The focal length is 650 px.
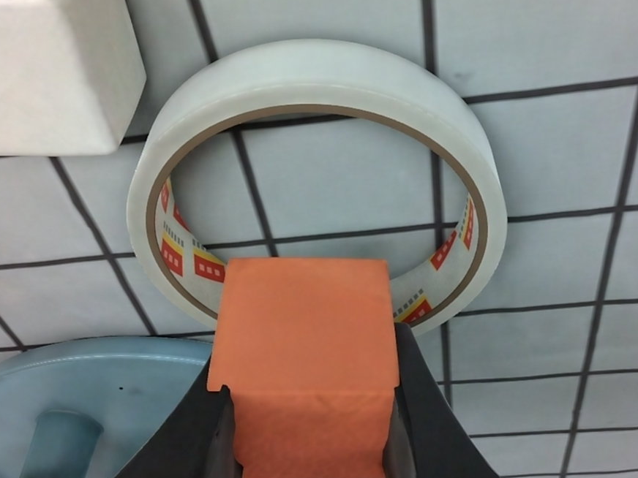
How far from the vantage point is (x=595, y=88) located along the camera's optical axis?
145 mm

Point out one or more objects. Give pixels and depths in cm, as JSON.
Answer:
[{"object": "orange block", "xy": [321, 336], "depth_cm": 12.4}, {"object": "white tape roll", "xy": [224, 88], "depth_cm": 13.1}]

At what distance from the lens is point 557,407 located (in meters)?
0.240

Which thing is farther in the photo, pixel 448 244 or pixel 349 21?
pixel 448 244

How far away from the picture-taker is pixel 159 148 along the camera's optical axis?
0.451ft

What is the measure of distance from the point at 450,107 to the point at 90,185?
9.4 centimetres

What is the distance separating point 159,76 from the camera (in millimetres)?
147

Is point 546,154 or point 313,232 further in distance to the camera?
point 313,232

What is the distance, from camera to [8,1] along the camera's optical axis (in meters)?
0.105

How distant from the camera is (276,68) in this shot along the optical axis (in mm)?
131

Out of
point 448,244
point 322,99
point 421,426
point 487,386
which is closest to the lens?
point 421,426

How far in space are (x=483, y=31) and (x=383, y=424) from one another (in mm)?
83

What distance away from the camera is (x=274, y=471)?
0.445 ft

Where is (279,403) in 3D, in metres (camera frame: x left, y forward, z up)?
(0.007, 0.117, -0.029)

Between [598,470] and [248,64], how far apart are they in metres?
0.235

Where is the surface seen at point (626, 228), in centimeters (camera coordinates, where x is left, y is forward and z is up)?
(-8.3, 17.4, 0.3)

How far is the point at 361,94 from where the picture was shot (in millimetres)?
127

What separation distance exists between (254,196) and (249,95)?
4.7 centimetres
